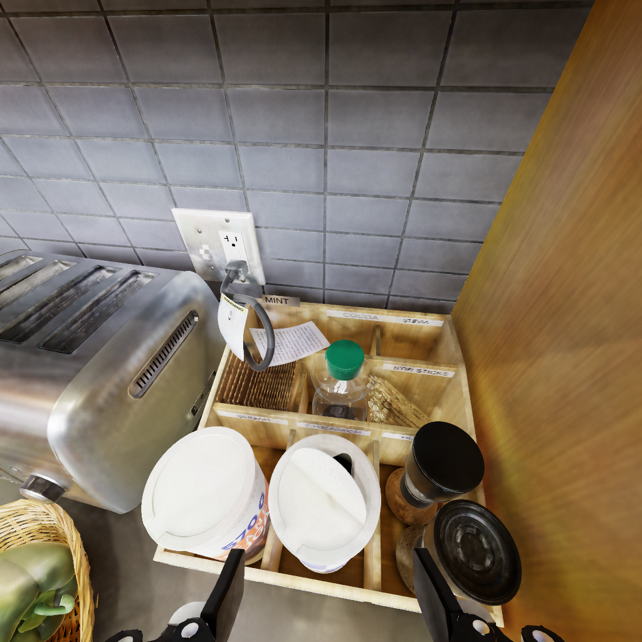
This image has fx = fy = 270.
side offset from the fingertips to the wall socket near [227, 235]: 5 in left
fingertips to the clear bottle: 1 in right; 3 in up; 5 in forward
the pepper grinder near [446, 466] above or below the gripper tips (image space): Above
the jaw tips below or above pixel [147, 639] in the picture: Above
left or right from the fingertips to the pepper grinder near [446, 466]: Right
